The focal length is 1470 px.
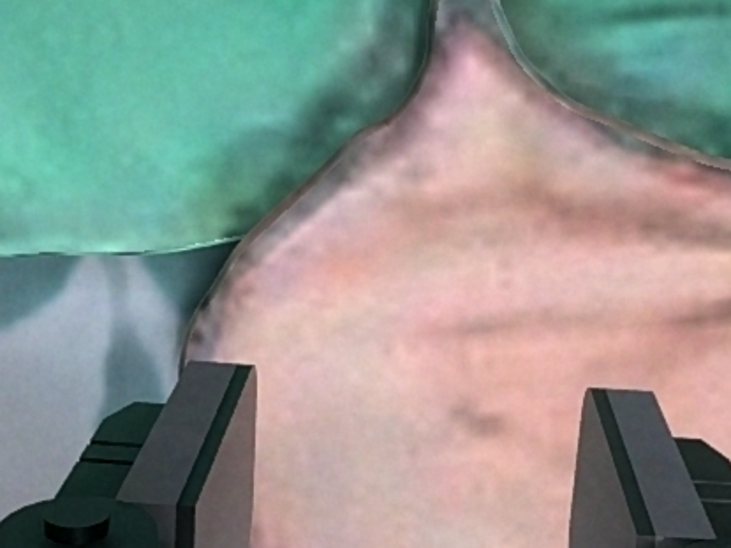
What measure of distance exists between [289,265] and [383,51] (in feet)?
0.12

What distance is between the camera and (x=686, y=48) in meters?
0.22

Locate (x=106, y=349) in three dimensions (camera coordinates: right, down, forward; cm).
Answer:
(-4.3, 1.3, 24.8)

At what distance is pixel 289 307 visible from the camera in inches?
9.11

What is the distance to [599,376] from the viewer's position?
236 millimetres

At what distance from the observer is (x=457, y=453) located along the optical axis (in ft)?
0.79

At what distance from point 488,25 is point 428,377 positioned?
5.9cm

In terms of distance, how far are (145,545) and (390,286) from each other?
4.77 inches

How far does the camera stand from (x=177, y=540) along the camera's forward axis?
0.396 ft

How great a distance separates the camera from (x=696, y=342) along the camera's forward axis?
234 millimetres

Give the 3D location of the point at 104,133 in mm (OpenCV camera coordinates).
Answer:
(-40, -22, 230)

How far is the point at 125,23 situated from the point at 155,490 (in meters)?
0.12

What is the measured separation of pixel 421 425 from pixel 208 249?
4.5 cm

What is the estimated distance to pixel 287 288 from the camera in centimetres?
22.9

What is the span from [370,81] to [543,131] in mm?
28

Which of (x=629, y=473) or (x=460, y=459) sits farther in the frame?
(x=460, y=459)

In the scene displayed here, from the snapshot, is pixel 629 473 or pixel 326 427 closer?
pixel 629 473

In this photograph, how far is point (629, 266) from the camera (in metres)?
0.23

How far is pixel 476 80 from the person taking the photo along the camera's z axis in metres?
0.22

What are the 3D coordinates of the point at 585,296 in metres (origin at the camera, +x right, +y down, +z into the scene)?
(0.035, 0.004, 0.232)
